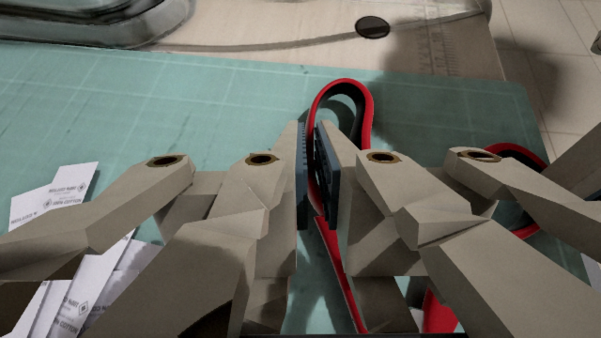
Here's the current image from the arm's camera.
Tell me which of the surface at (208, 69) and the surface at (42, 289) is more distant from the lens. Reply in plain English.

My answer is the surface at (208, 69).

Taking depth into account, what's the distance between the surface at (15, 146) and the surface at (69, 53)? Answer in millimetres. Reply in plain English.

approx 76 mm

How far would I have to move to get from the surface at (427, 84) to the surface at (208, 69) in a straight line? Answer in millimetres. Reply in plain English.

About 146 mm apart.

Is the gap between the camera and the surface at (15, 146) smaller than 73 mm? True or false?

False.

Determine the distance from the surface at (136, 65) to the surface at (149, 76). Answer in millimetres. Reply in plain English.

16 mm or so.

